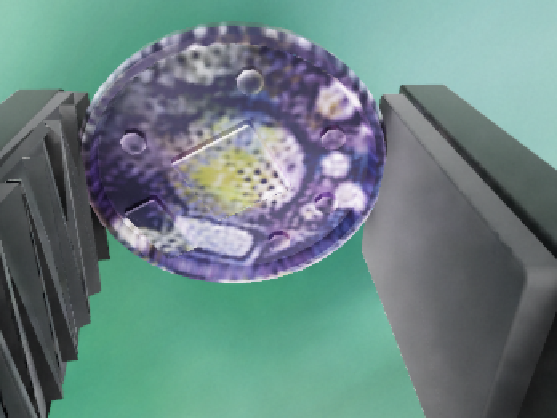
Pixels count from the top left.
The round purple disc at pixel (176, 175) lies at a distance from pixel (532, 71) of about one hundred fourteen millimetres.
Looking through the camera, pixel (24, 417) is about fifty-one millimetres away.
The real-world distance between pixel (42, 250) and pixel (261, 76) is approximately thirty-three millimetres.
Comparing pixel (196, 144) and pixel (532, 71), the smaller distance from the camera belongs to pixel (196, 144).
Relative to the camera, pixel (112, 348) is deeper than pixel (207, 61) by one hundred thirty-four millimetres.
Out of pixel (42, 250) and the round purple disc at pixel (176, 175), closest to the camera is pixel (42, 250).
